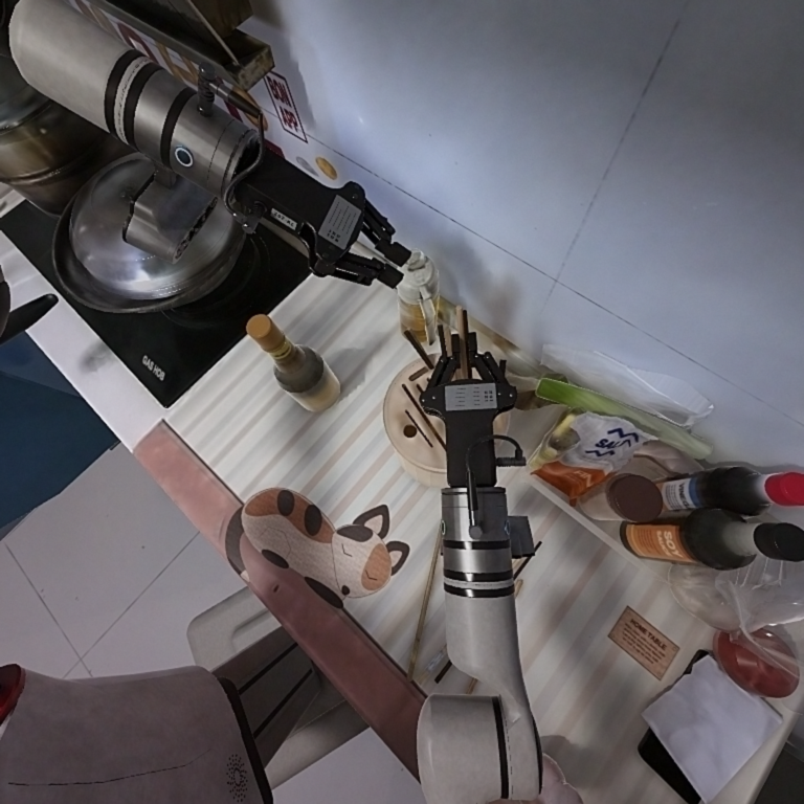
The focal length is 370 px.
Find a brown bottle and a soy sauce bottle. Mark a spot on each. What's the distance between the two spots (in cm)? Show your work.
Brown bottle: pixel (300, 374), depth ≈ 54.4 cm
Soy sauce bottle: pixel (716, 544), depth ≈ 38.0 cm
Offset in the image plane ≈ 51.0 cm
Depth offset = 54.4 - 38.0 = 16.4 cm
Straight-line distance = √(offset in the image plane² + depth offset²) = √(51.0² + 16.4²) = 53.6 cm
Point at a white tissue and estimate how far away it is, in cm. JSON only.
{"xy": [716, 745], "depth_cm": 45.8}
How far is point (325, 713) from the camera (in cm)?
99.2
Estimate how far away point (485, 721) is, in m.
0.267
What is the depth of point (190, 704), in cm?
39.5
